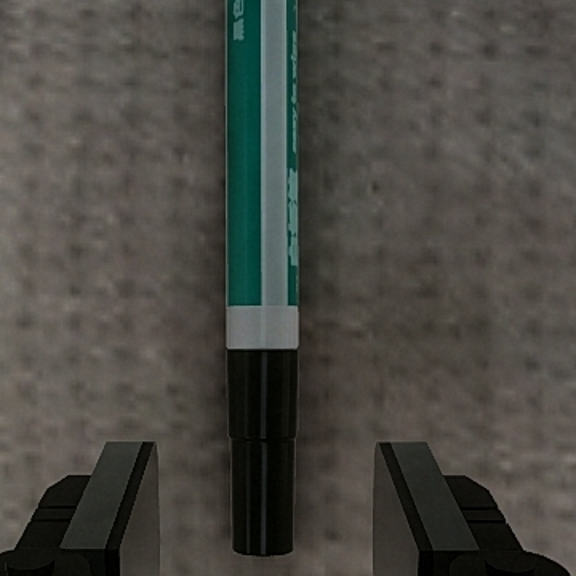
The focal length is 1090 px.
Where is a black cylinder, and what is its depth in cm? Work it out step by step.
Pixel: (269, 386)
Edges: (262, 348), (262, 556)
Size in pixels = 556 - 348 = 208 px
Physical size ≈ 4.4 cm
Distance = focal length × physical size / size in pixels = 1090 × 4.4 / 208 = 23.1 cm
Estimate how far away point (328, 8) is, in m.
0.249
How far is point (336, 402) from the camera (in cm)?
24.5
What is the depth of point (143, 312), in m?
0.247
